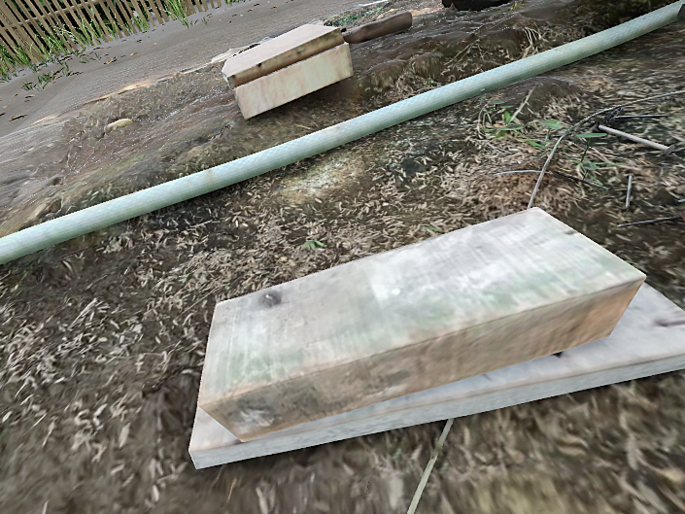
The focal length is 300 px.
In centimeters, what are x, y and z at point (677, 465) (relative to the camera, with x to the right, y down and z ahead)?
(14.0, 8.9, 13.1)

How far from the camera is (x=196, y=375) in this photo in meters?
0.20

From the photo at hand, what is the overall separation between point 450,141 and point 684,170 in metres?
0.19

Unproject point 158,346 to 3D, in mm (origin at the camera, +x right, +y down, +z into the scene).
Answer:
(-149, 72, 231)

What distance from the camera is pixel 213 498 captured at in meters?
0.15

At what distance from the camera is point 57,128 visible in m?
0.84

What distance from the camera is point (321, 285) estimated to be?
0.532ft

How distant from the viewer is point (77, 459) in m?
0.17

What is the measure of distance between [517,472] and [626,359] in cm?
7.2

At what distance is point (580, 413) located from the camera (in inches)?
5.87

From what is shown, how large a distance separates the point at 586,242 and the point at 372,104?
0.41 m

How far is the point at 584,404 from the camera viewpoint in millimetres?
150

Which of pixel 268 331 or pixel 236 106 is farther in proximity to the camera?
pixel 236 106

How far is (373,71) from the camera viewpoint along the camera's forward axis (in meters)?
0.50

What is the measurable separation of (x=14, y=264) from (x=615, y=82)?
0.74 meters

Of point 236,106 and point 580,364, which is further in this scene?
point 236,106
